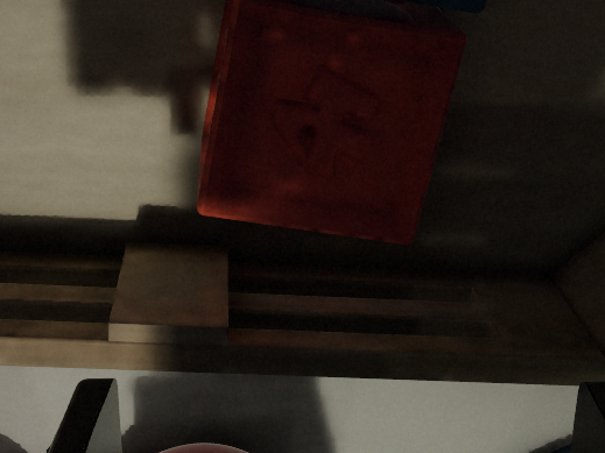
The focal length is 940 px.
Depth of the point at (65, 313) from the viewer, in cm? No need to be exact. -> Around 26 centimetres.
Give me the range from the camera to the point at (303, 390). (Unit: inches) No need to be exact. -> Maybe 12 inches.
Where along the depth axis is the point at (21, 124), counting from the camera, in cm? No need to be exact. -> Its depth is about 26 centimetres.
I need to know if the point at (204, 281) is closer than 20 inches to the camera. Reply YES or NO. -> YES.
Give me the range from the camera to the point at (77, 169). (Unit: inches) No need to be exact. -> Depth: 11 inches.
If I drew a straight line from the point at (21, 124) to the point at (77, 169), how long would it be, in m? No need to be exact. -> The distance is about 0.02 metres.
